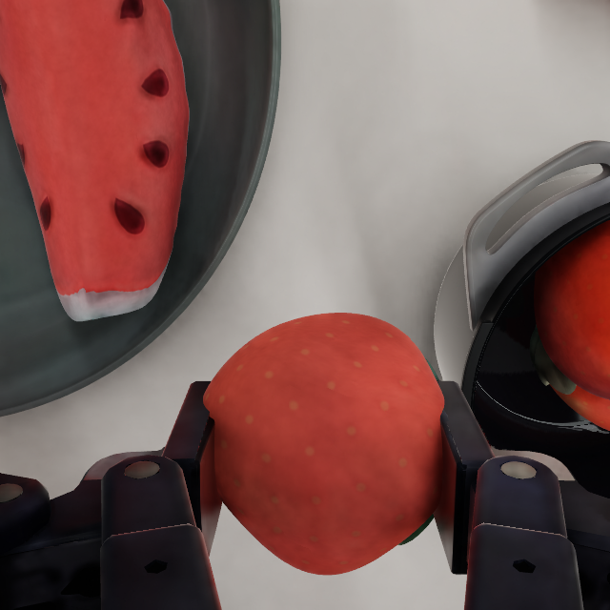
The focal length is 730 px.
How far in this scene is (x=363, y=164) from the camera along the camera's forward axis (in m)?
0.259

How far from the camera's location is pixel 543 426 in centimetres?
28.4

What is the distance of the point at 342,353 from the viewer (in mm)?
134

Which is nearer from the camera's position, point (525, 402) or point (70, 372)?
point (70, 372)

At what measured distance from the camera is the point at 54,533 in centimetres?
10.1

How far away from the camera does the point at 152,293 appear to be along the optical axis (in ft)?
0.725

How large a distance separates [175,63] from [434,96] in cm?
9.0

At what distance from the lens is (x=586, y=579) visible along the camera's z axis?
0.334 feet

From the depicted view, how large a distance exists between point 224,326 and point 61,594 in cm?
17.8

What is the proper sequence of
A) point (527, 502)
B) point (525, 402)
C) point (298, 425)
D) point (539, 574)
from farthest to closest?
point (525, 402)
point (298, 425)
point (527, 502)
point (539, 574)

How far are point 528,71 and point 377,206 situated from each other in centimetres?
6.9

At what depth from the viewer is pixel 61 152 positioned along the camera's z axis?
20.2cm

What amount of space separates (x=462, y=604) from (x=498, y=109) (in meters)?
0.204

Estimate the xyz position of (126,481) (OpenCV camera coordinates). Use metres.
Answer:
(-0.026, 0.025, 0.104)

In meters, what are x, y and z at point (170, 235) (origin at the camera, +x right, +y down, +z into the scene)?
(-0.042, -0.021, 0.225)

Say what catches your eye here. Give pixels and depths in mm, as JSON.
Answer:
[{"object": "red strawberry", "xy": [367, 487], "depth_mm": 122}]

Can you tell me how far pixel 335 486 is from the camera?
0.400ft

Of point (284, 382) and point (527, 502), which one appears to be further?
point (284, 382)
